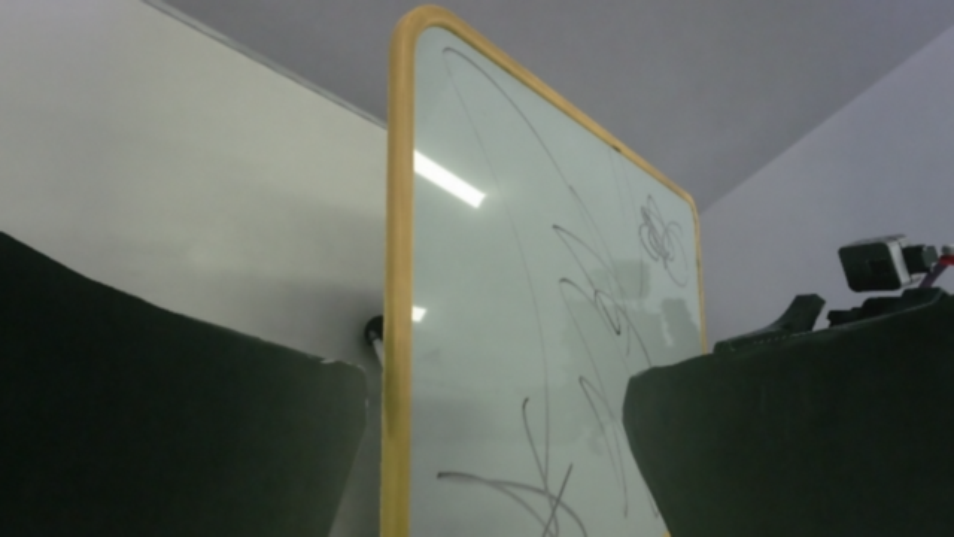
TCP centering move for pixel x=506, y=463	Right 0.005 m, down 0.063 m.
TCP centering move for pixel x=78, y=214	Left 0.152 m, up 0.000 m.
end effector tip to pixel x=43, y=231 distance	0.172 m.
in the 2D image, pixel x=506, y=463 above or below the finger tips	Below.
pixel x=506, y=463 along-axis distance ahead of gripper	0.033 m.
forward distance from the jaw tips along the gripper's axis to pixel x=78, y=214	0.090 m.
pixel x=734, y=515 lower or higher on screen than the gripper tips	Lower.
